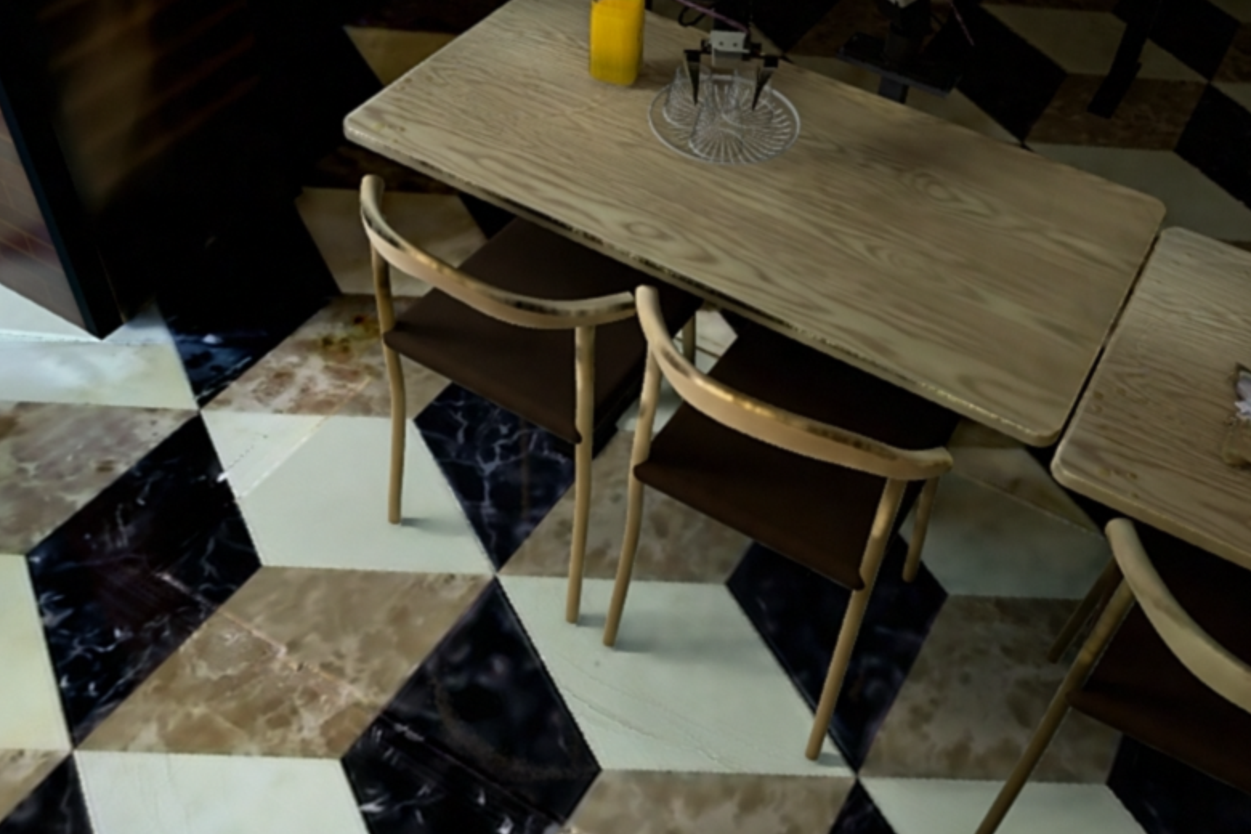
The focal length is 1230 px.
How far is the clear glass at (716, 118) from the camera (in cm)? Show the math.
Real size ≈ 10.2 cm
Edges: (716, 93), (716, 158)
Apparent size = 158 - 93 = 65 px
Depth = focal length × real size / apparent size = 1230 × 10.2 / 65 = 193.0 cm
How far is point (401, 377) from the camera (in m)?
2.08
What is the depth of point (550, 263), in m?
2.14
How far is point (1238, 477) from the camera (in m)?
1.56
